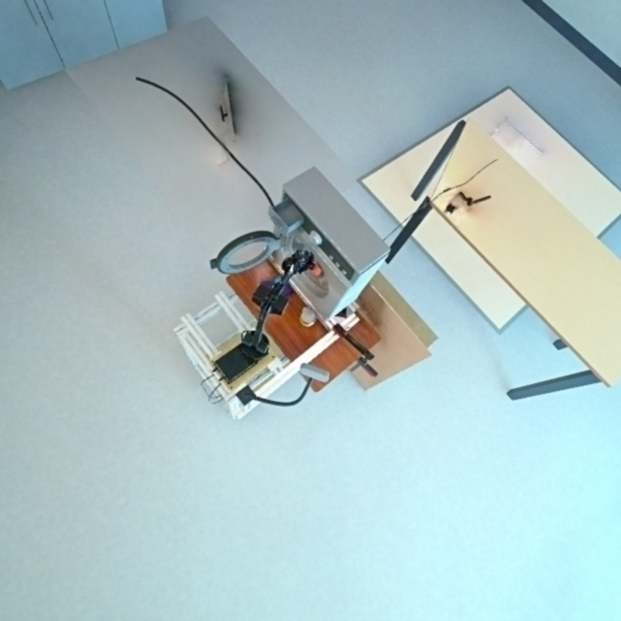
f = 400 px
The range offset of pixel [521, 392] beyond the washing machine soap drawer at [277, 214] is 1.03 metres.
Measured in 3D, the distance from pixel [308, 180] to pixel [283, 219] is 0.15 metres.
Seen from the camera, of pixel [298, 301] and pixel [308, 180] the further one is pixel [298, 301].
Measured from the camera, the washing machine door at [256, 249] is 1.47 metres away.
Judging by eye, pixel [283, 219] is 1.32 metres from the camera.
